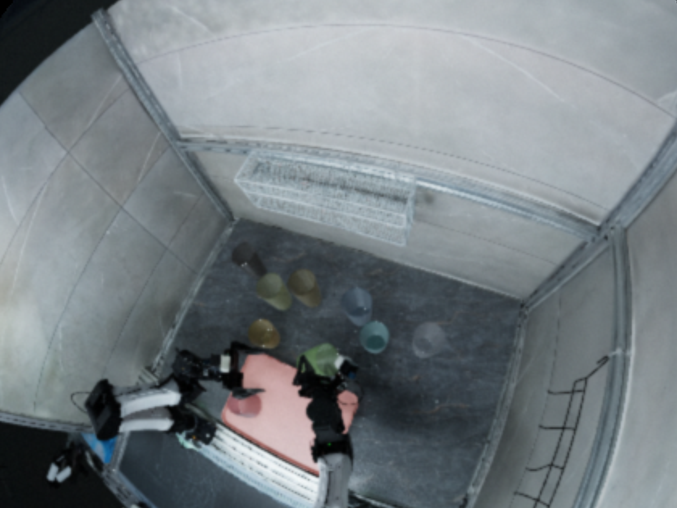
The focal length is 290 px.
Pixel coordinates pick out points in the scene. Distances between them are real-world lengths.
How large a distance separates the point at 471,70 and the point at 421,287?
68.0cm

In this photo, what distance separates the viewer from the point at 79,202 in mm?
584

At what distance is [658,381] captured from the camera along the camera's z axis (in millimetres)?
202

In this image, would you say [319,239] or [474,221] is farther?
[319,239]

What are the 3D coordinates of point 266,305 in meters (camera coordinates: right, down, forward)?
(-0.243, 0.173, 0.967)

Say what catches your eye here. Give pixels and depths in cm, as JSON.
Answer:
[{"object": "yellow-green glass", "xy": [266, 291], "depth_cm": 90.8}, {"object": "tall amber glass", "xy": [307, 278], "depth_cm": 89.6}, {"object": "dark grey glass", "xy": [242, 258], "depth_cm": 97.7}, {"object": "tall clear glass", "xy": [427, 342], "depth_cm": 81.4}, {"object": "white basket", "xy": [261, 162], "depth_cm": 75.4}, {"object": "tall blue glass", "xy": [361, 299], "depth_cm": 85.5}]

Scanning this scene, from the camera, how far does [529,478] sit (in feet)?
1.375

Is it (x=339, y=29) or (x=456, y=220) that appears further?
(x=456, y=220)

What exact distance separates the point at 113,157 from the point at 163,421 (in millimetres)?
757

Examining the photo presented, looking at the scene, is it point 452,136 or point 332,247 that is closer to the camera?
point 452,136

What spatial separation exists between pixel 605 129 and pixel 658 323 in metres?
0.312

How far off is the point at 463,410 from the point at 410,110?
2.538ft

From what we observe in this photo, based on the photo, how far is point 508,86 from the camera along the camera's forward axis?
0.352 metres

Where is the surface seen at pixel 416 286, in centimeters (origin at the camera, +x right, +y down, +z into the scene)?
(25.0, 10.2, 91.7)

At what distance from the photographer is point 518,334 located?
2.618ft

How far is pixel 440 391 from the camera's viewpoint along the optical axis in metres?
0.747

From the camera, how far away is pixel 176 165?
884 mm

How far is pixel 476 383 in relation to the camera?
73.7cm
